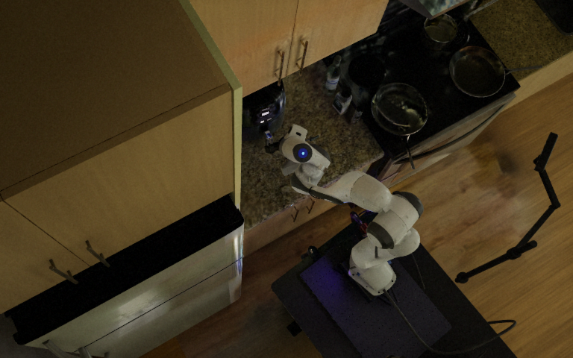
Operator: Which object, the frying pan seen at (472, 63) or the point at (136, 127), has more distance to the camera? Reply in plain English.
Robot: The frying pan seen at (472, 63) is deeper.
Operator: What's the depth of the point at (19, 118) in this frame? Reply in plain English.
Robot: Approximately 3.4 feet.
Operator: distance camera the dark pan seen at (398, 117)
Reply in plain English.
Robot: Its depth is about 8.8 feet.
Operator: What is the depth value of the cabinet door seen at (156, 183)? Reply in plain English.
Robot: About 4.2 feet.
